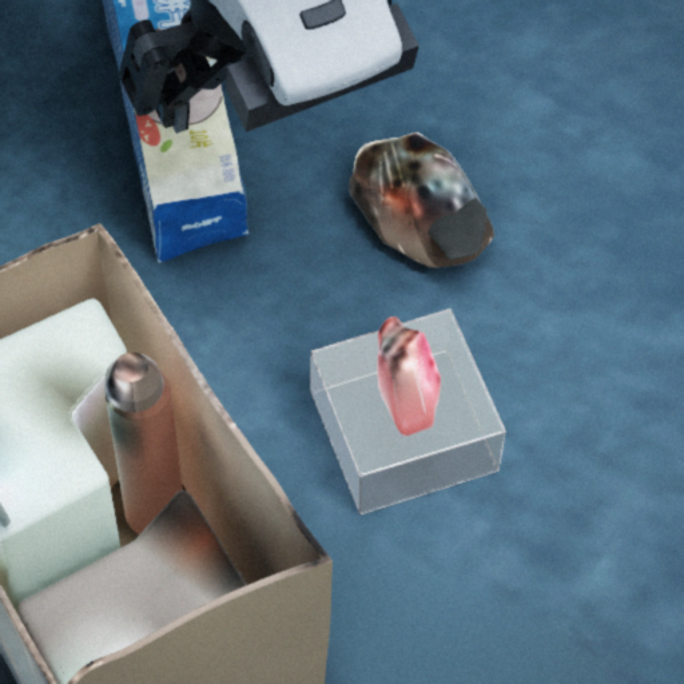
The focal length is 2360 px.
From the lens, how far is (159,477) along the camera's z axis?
1.198 metres

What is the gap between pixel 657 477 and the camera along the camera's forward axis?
4.197ft

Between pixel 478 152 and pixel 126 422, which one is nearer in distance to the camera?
pixel 126 422

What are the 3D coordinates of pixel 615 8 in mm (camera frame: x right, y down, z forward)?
(168, -205, 1449)

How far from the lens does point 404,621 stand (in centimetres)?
123.4

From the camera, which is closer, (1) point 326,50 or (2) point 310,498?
(1) point 326,50

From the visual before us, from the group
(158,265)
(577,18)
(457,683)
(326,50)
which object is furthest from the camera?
(577,18)

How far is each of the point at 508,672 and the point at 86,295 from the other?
0.292 m

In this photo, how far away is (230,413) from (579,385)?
7.63 inches

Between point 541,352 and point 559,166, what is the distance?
5.06 inches

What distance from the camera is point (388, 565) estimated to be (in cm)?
125.1

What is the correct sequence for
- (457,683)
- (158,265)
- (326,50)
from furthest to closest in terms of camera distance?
(158,265), (457,683), (326,50)

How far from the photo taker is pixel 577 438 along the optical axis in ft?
4.238

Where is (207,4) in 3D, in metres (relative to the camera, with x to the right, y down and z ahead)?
(-0.066, -0.165, 1.158)

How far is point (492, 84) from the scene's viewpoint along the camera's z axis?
1418 millimetres

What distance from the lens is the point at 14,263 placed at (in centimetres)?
116.4

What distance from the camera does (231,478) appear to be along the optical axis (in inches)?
45.73

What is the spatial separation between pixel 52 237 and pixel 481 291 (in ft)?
0.816

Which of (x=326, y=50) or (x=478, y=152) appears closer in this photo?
(x=326, y=50)

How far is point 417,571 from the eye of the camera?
1250mm

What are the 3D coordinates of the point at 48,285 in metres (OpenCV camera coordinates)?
(-0.148, -0.029, 1.193)

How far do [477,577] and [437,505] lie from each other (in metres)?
0.047

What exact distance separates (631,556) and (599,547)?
0.058ft
